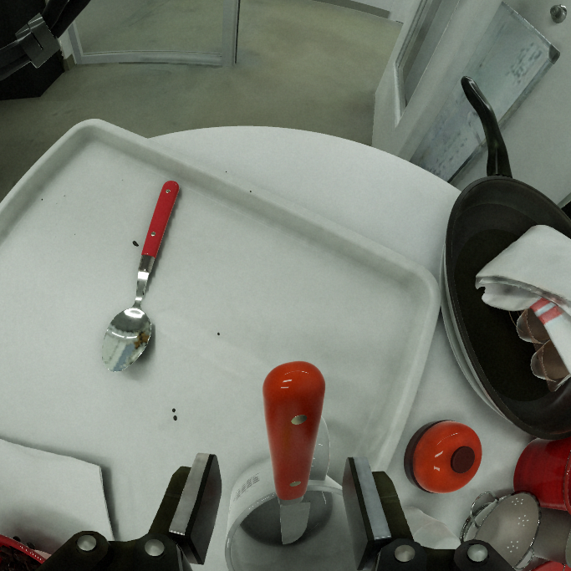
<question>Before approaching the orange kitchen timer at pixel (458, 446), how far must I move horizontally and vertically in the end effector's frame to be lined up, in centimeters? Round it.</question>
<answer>14 cm right; 9 cm down</answer>
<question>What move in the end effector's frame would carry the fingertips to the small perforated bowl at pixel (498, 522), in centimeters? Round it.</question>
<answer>21 cm right; 20 cm down; 6 cm forward</answer>
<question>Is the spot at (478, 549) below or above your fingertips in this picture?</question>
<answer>below</answer>
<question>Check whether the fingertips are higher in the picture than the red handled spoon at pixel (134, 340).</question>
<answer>no</answer>
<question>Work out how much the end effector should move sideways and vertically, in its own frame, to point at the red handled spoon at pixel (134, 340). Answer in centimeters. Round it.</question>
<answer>12 cm left; 1 cm down</answer>
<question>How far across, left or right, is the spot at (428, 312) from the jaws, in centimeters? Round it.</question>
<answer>12 cm right</answer>
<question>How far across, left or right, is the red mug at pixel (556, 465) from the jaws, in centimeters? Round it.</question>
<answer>25 cm right</answer>
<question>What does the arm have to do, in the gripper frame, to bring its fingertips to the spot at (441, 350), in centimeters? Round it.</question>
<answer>15 cm right; 4 cm down; 17 cm forward</answer>
